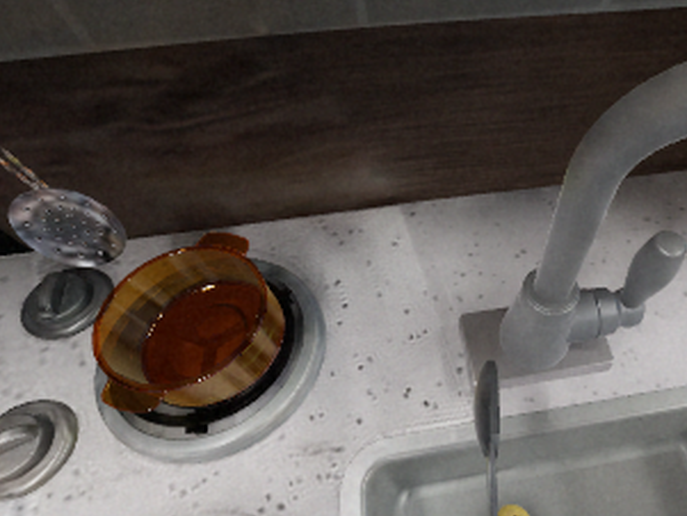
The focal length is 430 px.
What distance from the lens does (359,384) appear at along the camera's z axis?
26.7 centimetres

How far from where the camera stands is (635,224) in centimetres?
28.0

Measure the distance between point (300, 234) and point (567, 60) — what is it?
218 mm

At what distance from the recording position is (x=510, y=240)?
0.984 feet

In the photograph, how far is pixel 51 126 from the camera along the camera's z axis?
302 mm

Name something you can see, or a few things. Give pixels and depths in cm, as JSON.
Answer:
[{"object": "stove knob", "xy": [26, 446], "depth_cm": 28.7}, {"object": "orange clear pot", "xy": [190, 339], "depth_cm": 29.0}, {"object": "skimmer ladle", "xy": [108, 222], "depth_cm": 27.9}, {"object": "grey spoon", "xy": [485, 398], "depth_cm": 13.3}]

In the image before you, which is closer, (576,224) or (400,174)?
(576,224)

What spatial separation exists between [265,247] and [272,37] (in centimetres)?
14.5

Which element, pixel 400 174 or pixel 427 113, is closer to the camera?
pixel 427 113

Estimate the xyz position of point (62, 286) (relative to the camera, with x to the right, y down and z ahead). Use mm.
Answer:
(-165, 23, 348)

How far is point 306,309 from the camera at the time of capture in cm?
29.4

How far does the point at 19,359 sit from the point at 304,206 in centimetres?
19.9

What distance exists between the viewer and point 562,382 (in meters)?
0.231

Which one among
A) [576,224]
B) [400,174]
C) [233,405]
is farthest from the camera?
[400,174]

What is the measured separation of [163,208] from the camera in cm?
35.3

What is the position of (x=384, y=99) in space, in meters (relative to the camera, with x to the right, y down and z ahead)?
(0.034, -0.094, 0.271)

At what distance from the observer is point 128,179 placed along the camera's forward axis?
1.087 ft

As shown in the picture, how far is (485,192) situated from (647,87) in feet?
0.766
